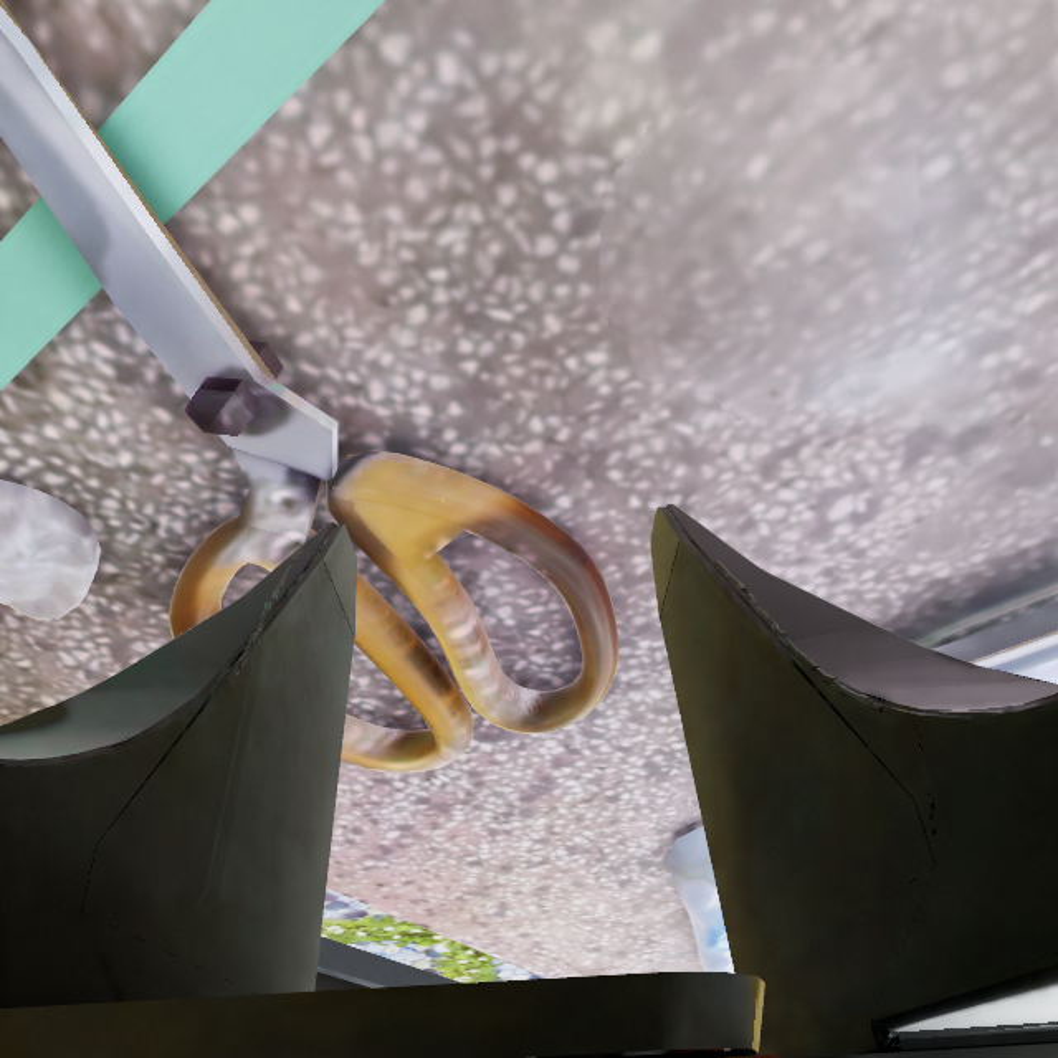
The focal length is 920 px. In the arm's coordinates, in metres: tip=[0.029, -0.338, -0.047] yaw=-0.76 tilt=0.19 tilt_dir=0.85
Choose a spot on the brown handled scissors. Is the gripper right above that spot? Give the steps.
Brown handled scissors: at (133, 270)
Spot straight below the gripper: (496, 359)
Error right in the image ≈ -0.056 m
Error up in the image ≈ 0.028 m
Image right, in the arm's axes = (cos(yaw), sin(yaw)) = (cos(-0.76), sin(-0.76)) = (0.725, -0.689)
Image up, in the arm's axes = (-sin(yaw), cos(yaw)) = (0.689, 0.725)
Move = error right × image right + error up × image up = -0.056 × (0.725, -0.689) + 0.028 × (0.689, 0.725) = (-0.021, 0.059) m
Target = tip + move = (0.029, -0.338) + (-0.021, 0.059) = (0.008, -0.279) m
Length of the move = √((-0.021)² + 0.059²) = 0.063 m
Lined up (within 0.02 m)? 0.063 ≥ 0.02, so no
